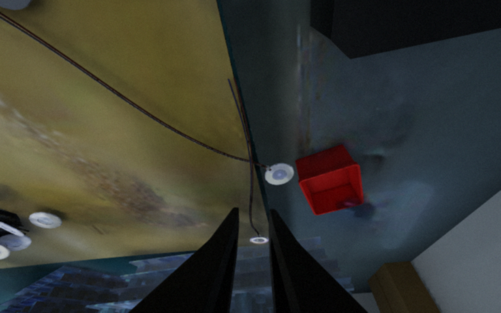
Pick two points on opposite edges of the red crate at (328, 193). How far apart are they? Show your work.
Physical size ~ 32.3 cm
Edges: (300, 187), (360, 172)
Size in pixels = sqrt((360 - 300)**2 + (187 - 172)**2) = 62 px
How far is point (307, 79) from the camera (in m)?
0.800
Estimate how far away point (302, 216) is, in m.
1.640
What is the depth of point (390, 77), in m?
0.805
